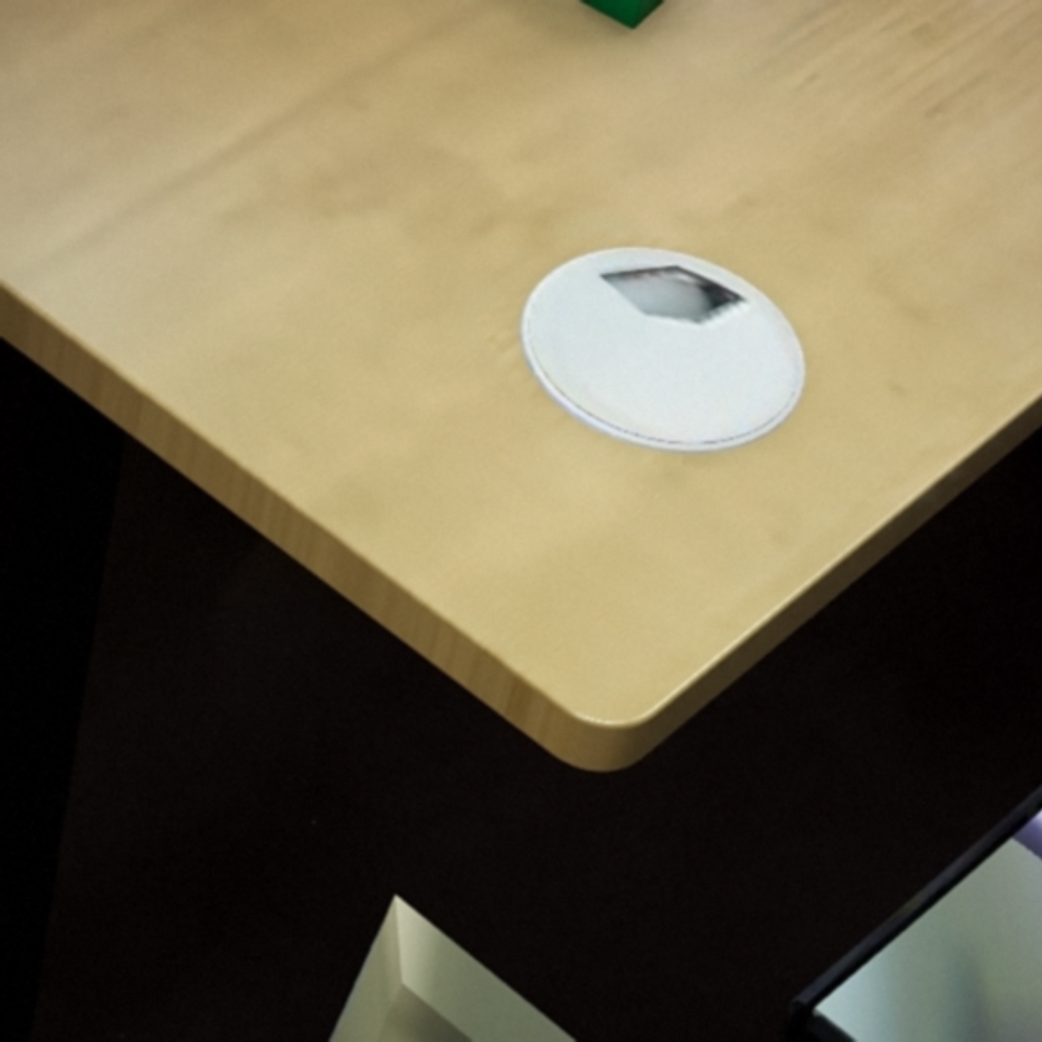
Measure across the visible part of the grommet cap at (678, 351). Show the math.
Physical size ≈ 8.9 cm
Opposite edges: (533, 303), (793, 389)
Size in the image = √((793 - 533)² + (389 - 303)²) = 274 px
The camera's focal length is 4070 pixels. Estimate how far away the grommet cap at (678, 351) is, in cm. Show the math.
Depth = focal length × physical size / size in the image = 4070 × 8.9 / 274 = 132.2 cm
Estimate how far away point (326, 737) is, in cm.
220.9
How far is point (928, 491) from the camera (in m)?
1.303
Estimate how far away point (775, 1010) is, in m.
2.144
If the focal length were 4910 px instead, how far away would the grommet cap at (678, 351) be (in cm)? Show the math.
Depth = focal length × physical size / size in the image = 4910 × 8.9 / 274 = 159.5 cm
